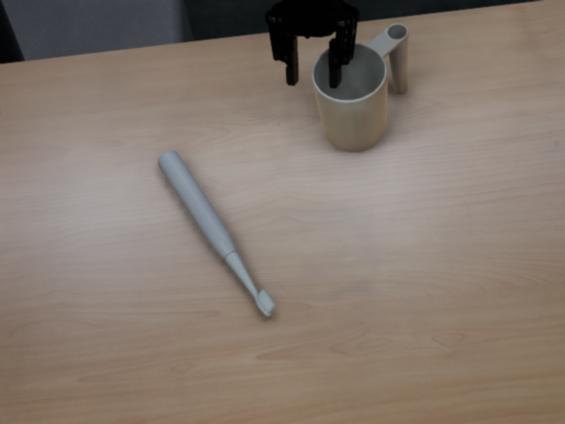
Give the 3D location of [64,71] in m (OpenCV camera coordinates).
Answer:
(-0.240, -0.155, 1.783)

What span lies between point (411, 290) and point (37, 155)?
435mm

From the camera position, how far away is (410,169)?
1656mm

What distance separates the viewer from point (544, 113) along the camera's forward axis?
1676 millimetres

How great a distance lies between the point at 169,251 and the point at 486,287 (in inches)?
12.63

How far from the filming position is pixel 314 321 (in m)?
1.570

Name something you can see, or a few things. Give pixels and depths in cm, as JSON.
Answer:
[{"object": "white electric toothbrush", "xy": [192, 192], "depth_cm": 164.2}, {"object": "white cup", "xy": [353, 102], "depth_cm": 159.2}]

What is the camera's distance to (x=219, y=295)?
1.599m

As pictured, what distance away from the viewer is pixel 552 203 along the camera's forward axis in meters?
1.613

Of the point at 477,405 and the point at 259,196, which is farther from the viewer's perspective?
the point at 259,196

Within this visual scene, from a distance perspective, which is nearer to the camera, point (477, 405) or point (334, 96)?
point (477, 405)

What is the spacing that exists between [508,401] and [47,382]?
44.2 centimetres

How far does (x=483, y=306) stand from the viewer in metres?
1.558

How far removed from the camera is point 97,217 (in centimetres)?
166.8

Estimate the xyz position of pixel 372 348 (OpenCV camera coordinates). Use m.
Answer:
(0.085, 0.130, 1.546)

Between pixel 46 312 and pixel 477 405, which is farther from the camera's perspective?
pixel 46 312

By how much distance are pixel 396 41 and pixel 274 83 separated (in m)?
0.170

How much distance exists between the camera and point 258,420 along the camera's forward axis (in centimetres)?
151.8
